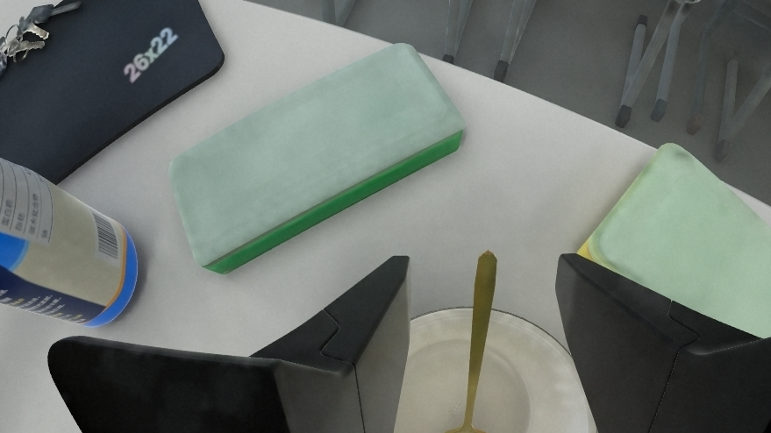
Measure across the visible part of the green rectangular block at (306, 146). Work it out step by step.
Real size: about 7.1 cm
Opposite edges: (280, 98), (341, 211)
Size in pixels = sqrt((341 - 280)^2 + (211 - 98)^2) = 128 px
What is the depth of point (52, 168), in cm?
26.0
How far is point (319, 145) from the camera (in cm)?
22.9
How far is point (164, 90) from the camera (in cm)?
28.1
